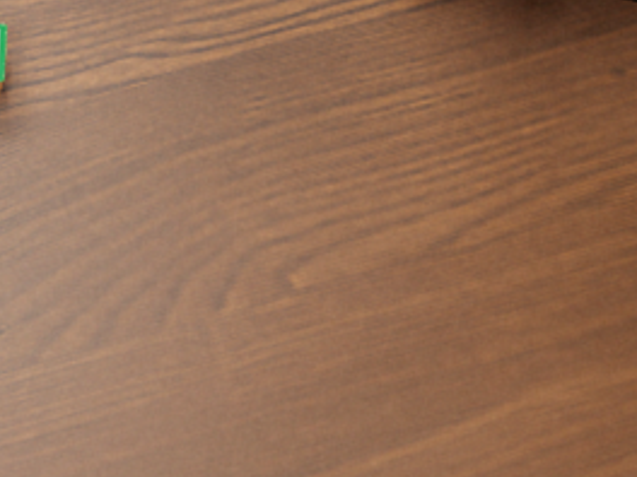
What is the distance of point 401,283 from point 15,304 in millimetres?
189

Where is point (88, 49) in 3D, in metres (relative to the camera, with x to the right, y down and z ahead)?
(-0.112, -0.092, 1.534)

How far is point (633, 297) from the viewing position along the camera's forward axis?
156.1 cm

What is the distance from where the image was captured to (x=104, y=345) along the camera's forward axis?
1500mm

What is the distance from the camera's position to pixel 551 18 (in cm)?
158.8

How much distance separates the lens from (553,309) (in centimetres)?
155.1

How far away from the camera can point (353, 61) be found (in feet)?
5.121

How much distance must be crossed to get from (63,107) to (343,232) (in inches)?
5.88

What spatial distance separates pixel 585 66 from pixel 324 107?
0.136m

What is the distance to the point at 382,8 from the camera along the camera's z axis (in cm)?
157.1

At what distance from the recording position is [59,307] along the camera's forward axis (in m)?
1.500

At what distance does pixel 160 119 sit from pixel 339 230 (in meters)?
0.102

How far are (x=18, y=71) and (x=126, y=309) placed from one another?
5.07 inches

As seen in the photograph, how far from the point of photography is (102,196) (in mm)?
1518

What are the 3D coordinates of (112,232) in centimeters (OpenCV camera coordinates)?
(-9.9, -0.3, 151.4)

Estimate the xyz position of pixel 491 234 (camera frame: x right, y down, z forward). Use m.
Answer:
(0.084, -0.002, 1.553)

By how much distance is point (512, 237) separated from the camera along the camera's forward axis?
1555mm
